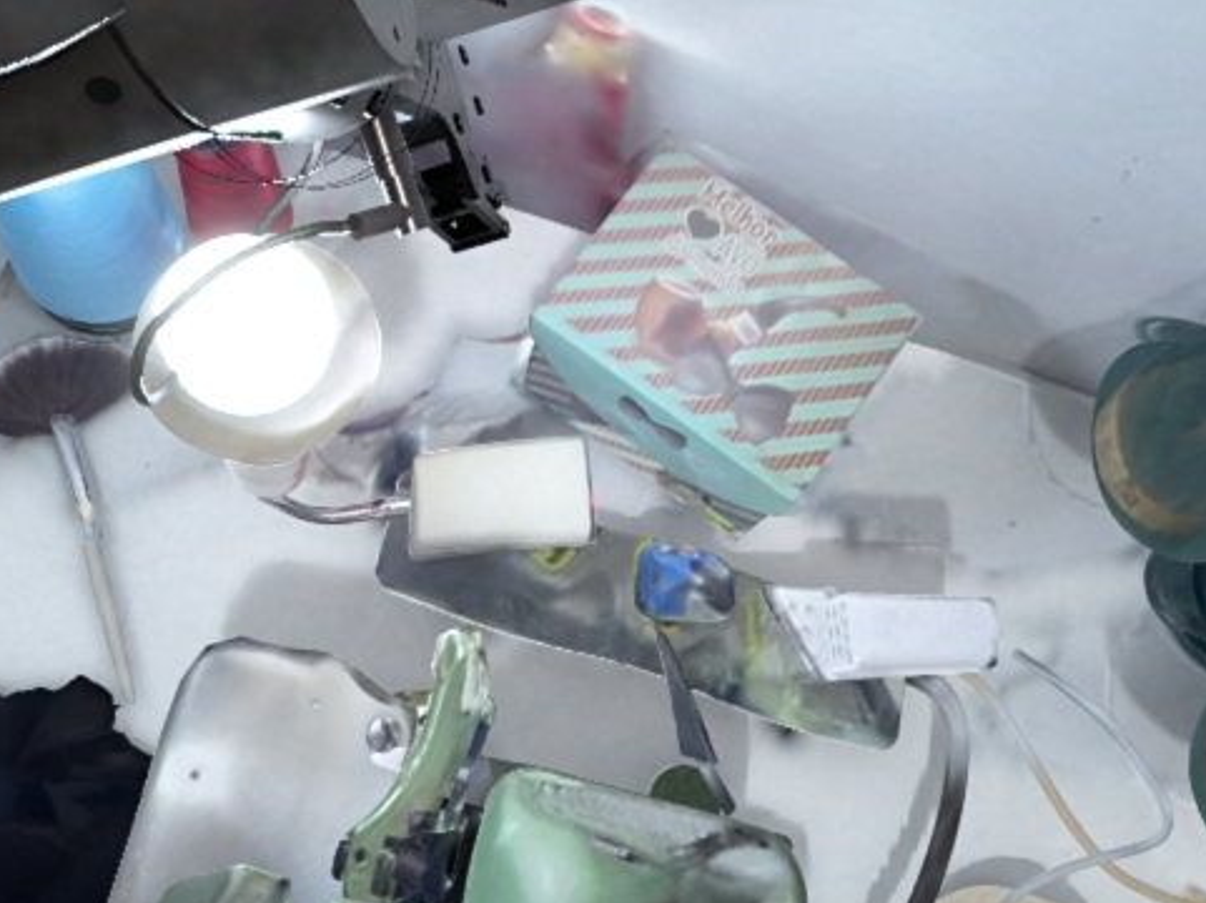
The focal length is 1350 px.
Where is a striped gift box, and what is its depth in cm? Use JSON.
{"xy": [781, 354], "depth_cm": 54.9}
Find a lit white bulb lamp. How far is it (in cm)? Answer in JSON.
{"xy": [267, 347], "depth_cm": 37.4}
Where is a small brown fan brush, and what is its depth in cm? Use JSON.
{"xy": [73, 372], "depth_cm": 60.4}
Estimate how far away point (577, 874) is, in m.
0.412
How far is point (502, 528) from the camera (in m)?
0.534
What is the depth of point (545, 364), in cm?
58.8
